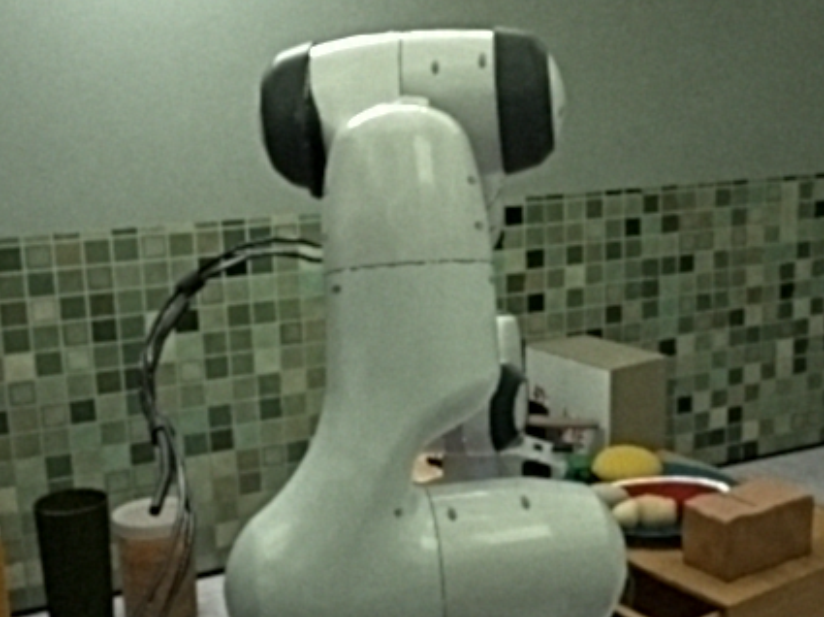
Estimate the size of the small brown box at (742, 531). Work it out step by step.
True size: about 15.5 cm
Edge pixels: (682, 548), (814, 511)
Size in pixels = sqrt((814 - 682)^2 + (548 - 511)^2) = 137 px
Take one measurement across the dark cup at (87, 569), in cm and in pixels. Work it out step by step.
True size: about 7.7 cm
Edge pixels: (43, 573), (112, 567)
Size in pixels = sqrt((112 - 43)^2 + (573 - 567)^2) = 69 px
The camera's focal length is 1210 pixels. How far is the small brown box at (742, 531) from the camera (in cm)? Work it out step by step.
Distance from the camera = focal length * true size / size in pixels = 1210 * 15.5 / 137 = 136.9 cm
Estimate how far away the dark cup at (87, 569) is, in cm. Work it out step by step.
Distance from the camera = focal length * true size / size in pixels = 1210 * 7.7 / 69 = 135.0 cm
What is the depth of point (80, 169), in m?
1.472
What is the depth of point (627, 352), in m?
1.750
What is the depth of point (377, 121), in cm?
74.7
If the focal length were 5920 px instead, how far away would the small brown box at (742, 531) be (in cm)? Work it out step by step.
Distance from the camera = focal length * true size / size in pixels = 5920 * 15.5 / 137 = 669.8 cm
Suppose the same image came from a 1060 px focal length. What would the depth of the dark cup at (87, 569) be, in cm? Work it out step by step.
Distance from the camera = focal length * true size / size in pixels = 1060 * 7.7 / 69 = 118.3 cm
